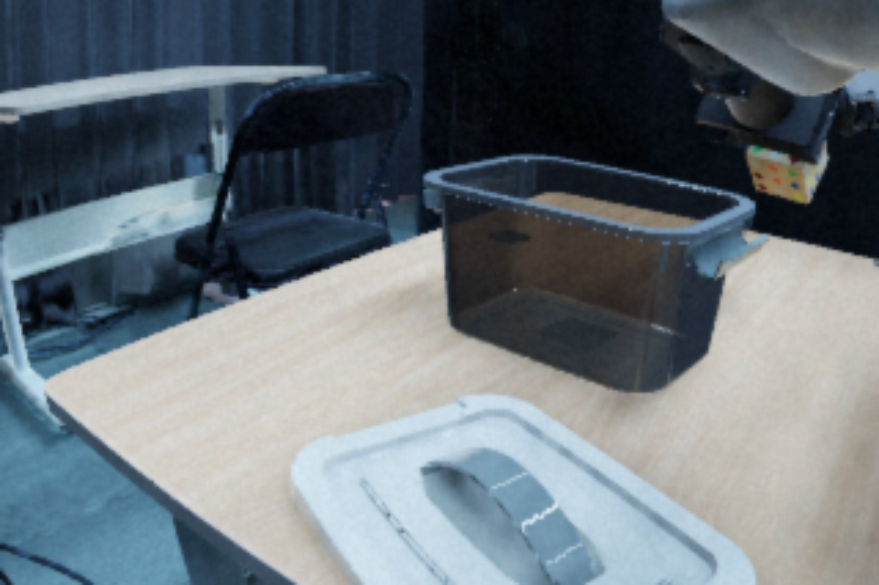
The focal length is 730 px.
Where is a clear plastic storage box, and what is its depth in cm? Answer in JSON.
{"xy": [611, 234], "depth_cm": 46.9}
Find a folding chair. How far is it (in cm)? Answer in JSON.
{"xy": [251, 240], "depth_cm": 131.8}
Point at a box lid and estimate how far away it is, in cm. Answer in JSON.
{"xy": [520, 556], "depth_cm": 34.4}
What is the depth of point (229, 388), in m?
0.488
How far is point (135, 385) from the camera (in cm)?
47.8
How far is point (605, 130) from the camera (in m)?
1.911
